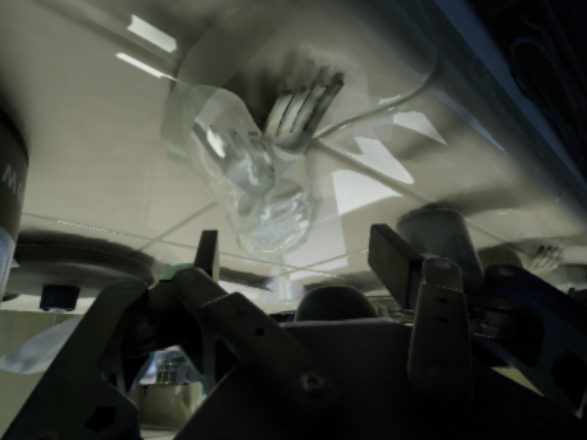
- The crumpled plastic packet located at 262,196 vs point 416,192, which is nearer the lens?
- The crumpled plastic packet located at 262,196 is closer to the camera.
- please estimate depth for point 55,333
- About 22.8 cm.
- How far does point 59,167 lie from the point of view of this shot?
- Estimated at 14.2 cm.
- Estimate the distance between the camera and point 122,285.
- It's roughly 10.3 cm from the lens.
- What's the range from the camera to point 487,437?
- It's roughly 7.2 cm from the lens.
- How long would a straight line from the crumpled plastic packet located at 262,196 to point 250,65 be?
- Approximately 6.3 cm.
